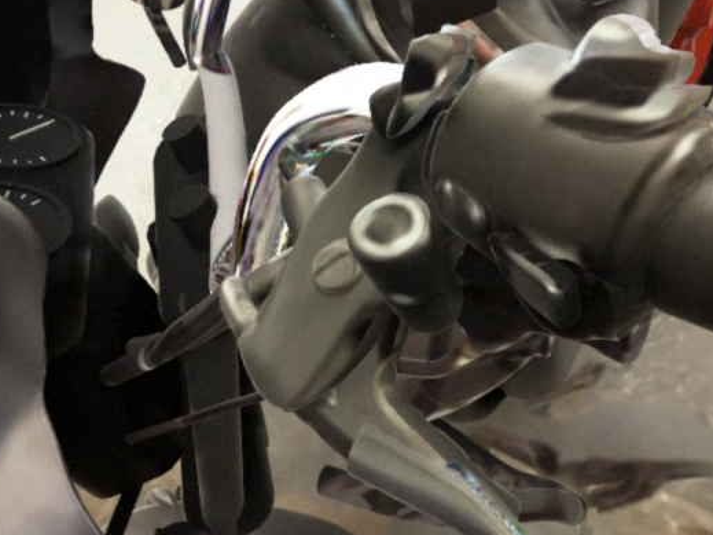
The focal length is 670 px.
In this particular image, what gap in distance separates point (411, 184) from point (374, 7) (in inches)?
14.12

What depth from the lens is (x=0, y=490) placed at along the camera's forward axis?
28.9 centimetres

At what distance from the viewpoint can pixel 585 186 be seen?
0.138m

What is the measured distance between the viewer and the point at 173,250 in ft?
1.257

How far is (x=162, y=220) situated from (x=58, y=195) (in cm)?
6.2

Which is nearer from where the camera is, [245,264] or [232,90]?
[245,264]

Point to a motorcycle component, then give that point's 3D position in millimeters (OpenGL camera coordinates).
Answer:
[616,57], at (56, 45, -148)

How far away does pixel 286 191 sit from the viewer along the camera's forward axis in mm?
211

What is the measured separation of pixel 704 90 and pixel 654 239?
32mm

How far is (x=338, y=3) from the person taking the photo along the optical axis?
48.8 centimetres

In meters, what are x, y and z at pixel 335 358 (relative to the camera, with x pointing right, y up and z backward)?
(-0.005, -0.023, -0.170)

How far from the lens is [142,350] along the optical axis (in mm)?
302

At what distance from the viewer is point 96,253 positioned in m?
0.457

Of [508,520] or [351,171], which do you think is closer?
[508,520]

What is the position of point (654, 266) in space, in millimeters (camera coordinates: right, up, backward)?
(61, 0, -141)

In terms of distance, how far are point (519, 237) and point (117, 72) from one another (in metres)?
0.484

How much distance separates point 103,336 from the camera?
0.413 m

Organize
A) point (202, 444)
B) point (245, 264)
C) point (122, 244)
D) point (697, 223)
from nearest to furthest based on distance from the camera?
point (697, 223), point (245, 264), point (202, 444), point (122, 244)
